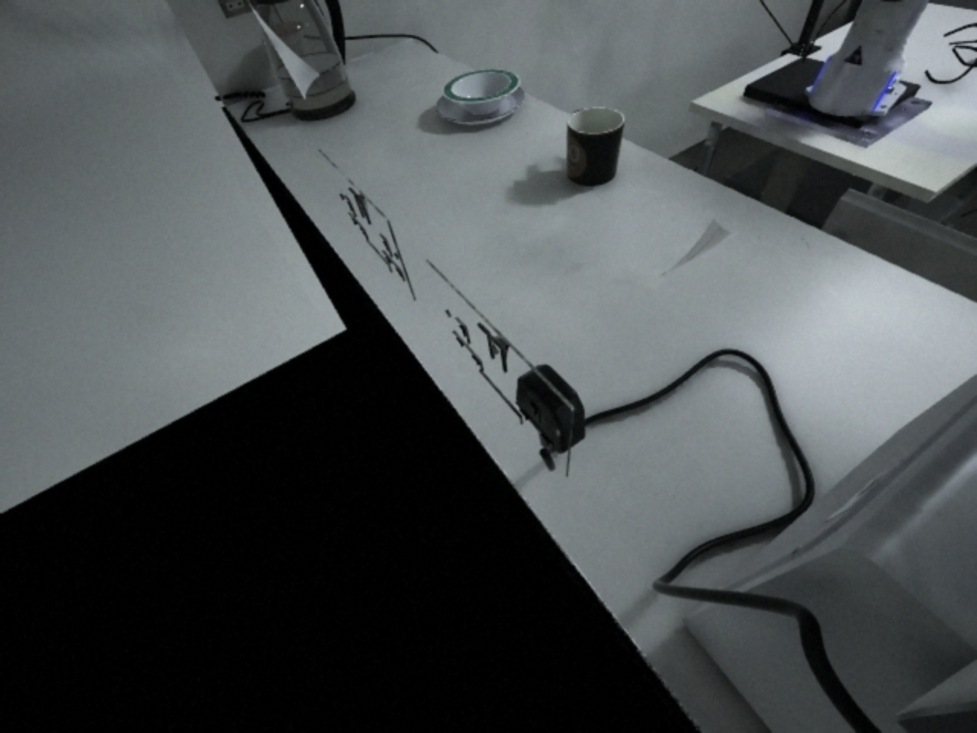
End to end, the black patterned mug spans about 5.0 inches.
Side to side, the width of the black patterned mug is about 3.4 inches.
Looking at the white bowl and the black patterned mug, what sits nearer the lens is the black patterned mug.
